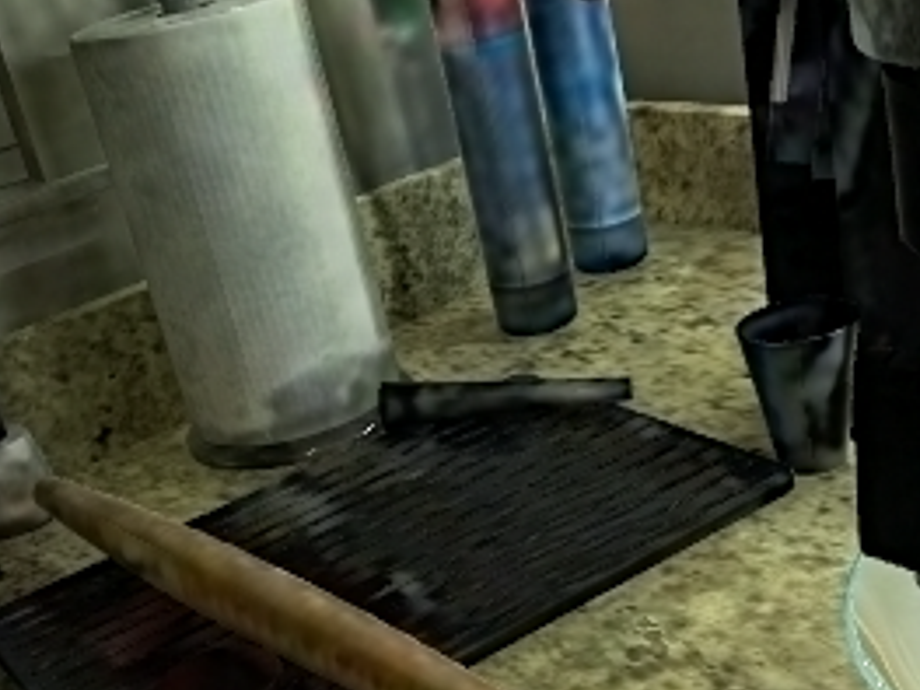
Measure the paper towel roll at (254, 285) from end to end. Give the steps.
Actual size ≈ 28.7 cm
Opposite edges: (185, 14), (295, 441)
Apparent size = √((295 - 185)² + (441 - 14)²) = 441 px
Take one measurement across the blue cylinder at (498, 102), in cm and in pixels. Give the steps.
Actual size ≈ 6.5 cm
Opposite edges: (451, 113), (538, 94)
Apparent size = √((538 - 451)² + (113 - 94)²) = 89 px
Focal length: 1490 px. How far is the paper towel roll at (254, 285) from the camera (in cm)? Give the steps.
Distance from the camera = focal length · actual size / apparent size = 1490 · 28.7 / 441 = 97.0 cm
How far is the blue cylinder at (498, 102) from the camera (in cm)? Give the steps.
Distance from the camera = focal length · actual size / apparent size = 1490 · 6.5 / 89 = 108.8 cm
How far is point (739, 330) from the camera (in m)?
0.836
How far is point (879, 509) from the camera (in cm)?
38.9
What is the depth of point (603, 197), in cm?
121.8
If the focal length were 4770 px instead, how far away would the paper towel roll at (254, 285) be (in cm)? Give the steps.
Distance from the camera = focal length · actual size / apparent size = 4770 · 28.7 / 441 = 310.4 cm
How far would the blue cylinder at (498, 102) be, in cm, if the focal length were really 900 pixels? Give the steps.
Distance from the camera = focal length · actual size / apparent size = 900 · 6.5 / 89 = 65.7 cm
